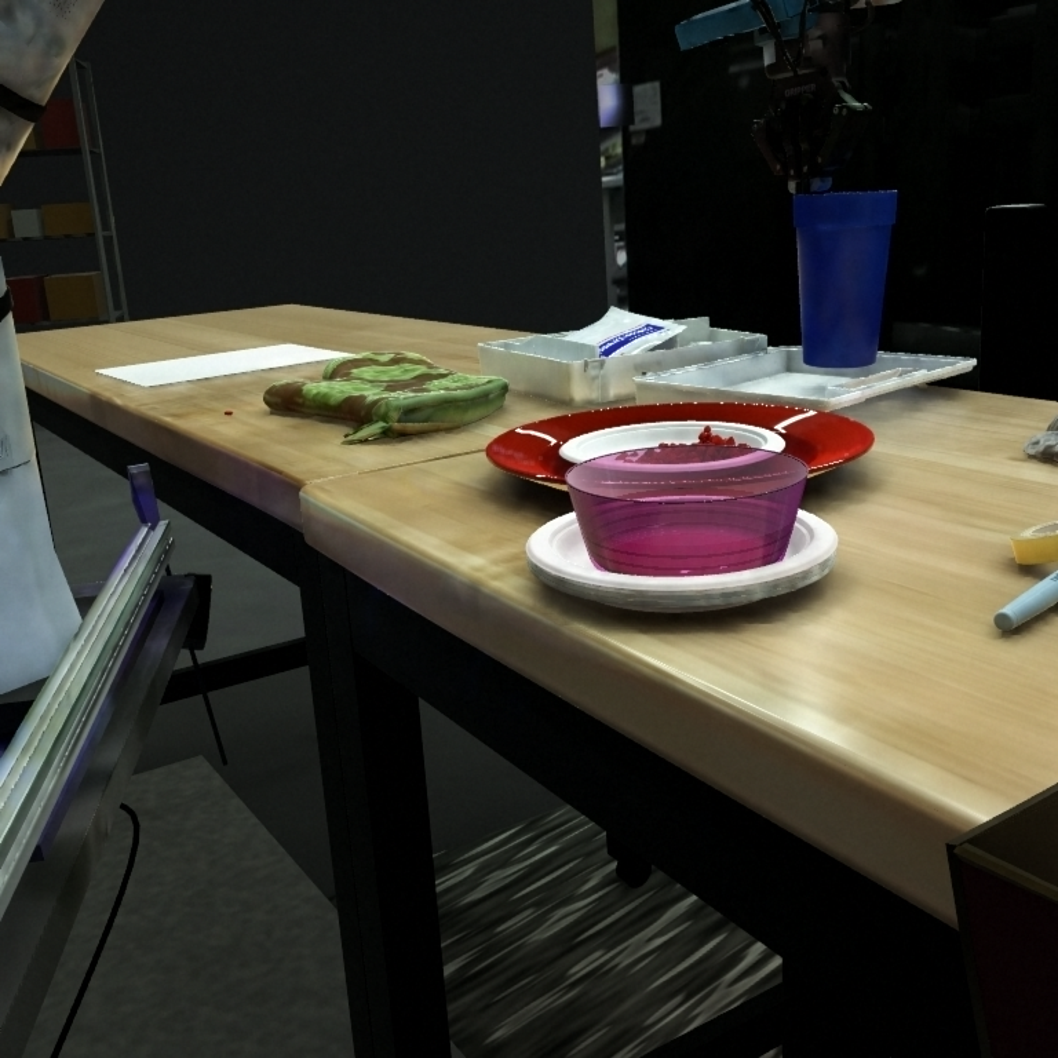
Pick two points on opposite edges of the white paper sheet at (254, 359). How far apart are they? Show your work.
Physical span ~ 28.1 cm
Edges: (119, 378), (329, 349)
Span in the image = sqrt((329 - 119)**2 + (378 - 349)**2) = 212 px
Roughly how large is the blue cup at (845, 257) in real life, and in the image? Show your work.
Physical span ~ 15.0 cm
Edges: (845, 191), (845, 367)
Span in the image = 367 - 191 = 176 px
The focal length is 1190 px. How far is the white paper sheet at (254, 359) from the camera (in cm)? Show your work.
Depth = focal length * physical span / span in the image = 1190 * 28.1 / 212 = 157.7 cm
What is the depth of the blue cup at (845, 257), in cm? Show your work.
Depth = focal length * physical span / span in the image = 1190 * 15.0 / 176 = 101.4 cm
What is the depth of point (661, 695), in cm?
49.4
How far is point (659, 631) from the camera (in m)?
0.53
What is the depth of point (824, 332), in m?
1.04
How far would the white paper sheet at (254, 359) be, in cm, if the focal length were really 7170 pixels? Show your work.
Depth = focal length * physical span / span in the image = 7170 * 28.1 / 212 = 950.4 cm
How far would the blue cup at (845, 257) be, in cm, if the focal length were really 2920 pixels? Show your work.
Depth = focal length * physical span / span in the image = 2920 * 15.0 / 176 = 248.9 cm
